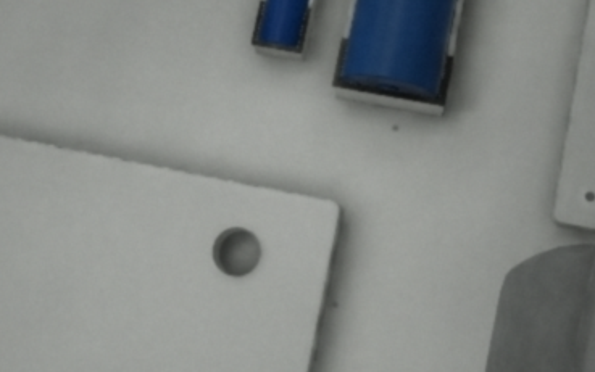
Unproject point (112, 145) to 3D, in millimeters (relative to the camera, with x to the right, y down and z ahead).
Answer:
(-68, -15, 406)

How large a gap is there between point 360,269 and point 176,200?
2.71 inches

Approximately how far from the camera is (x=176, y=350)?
0.381 metres

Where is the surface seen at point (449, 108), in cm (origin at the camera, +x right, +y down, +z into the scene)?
(5.4, -2.8, 39.6)

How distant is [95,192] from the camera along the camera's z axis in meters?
0.390

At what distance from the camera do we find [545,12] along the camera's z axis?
39.7cm

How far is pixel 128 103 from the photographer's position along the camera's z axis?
408mm

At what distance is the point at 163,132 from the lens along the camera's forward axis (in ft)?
1.329

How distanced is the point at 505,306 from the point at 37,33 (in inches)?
8.25

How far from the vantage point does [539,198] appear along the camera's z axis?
38.9cm

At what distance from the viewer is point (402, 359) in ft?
1.271

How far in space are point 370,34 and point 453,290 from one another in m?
0.094

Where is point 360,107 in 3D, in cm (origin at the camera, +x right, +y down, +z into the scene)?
(2.3, -2.9, 39.9)

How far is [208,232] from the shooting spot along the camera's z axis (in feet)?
1.263

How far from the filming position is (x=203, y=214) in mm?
386

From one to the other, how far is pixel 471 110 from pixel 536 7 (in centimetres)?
4.4
